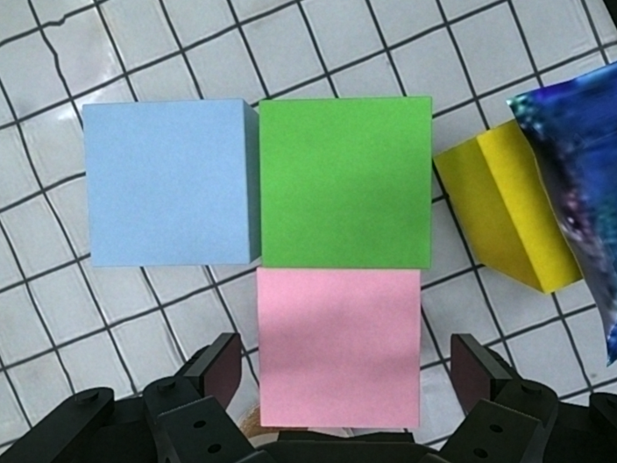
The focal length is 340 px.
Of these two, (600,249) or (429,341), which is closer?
(600,249)

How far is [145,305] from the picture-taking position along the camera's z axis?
0.229 m

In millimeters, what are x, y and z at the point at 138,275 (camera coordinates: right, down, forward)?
(-106, 27, 225)

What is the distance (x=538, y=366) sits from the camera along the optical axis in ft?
0.673

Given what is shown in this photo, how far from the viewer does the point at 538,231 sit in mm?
131

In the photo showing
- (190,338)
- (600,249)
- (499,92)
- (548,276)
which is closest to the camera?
(600,249)

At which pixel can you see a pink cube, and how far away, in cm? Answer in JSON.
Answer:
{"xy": [351, 324], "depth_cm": 14.4}

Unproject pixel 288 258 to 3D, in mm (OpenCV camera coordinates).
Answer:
(-7, 10, 144)

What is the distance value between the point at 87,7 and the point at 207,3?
0.249 feet

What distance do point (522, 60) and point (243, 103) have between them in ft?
0.551

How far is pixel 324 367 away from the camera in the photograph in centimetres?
14.7

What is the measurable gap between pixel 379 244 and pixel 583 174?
0.072 m

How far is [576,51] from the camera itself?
18.4 centimetres

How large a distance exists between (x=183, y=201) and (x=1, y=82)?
0.590ft

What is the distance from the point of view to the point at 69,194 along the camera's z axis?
222mm

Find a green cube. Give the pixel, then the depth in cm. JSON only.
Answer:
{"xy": [366, 199], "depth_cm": 13.7}

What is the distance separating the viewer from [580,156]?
3.91 inches

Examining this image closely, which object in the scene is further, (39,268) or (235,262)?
(39,268)

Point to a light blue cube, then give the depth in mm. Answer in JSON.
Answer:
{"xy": [166, 205], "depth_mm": 148}

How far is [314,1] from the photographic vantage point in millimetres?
198
